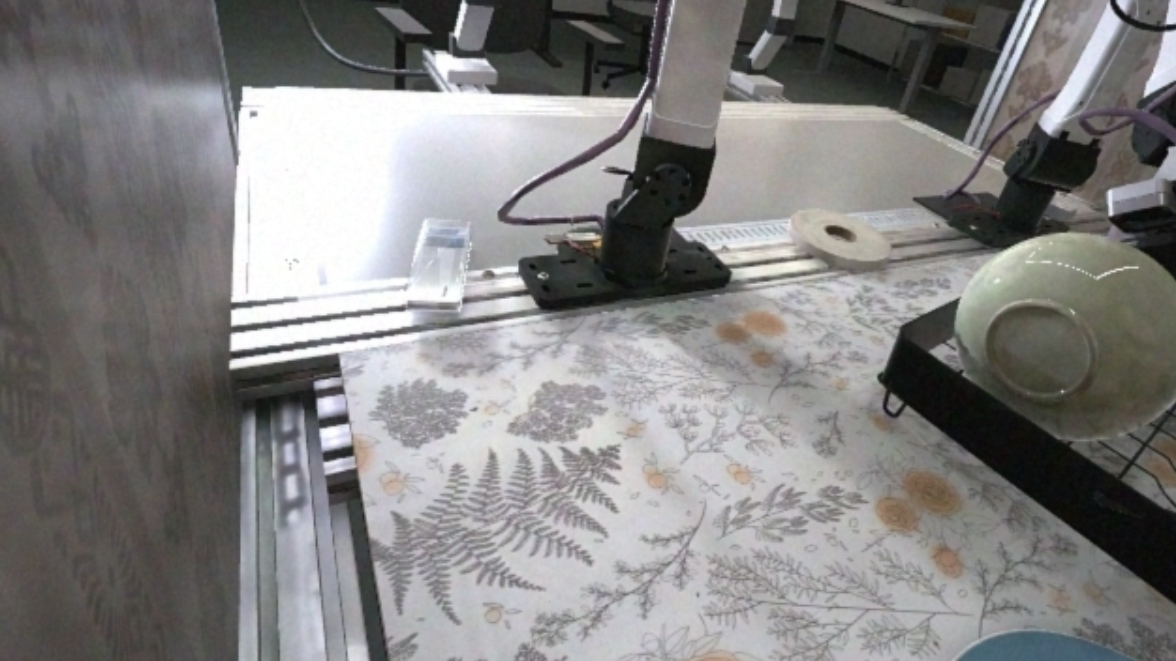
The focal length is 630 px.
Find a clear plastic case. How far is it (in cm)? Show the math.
Location: (449, 260)
Endpoints: (411, 262), (467, 270)
Size in pixels = sqrt((467 - 411)^2 + (270 - 262)^2) = 57 px
Actual size ≈ 4.6 cm
Distance from the camera = focal length * actual size / size in pixels = 630 * 4.6 / 57 = 50.8 cm
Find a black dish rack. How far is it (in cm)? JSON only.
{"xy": [955, 408], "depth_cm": 45.2}
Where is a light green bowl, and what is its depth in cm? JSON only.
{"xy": [1107, 350], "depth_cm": 41.3}
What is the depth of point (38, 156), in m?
0.15
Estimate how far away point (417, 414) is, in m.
0.42
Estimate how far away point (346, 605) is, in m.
0.35
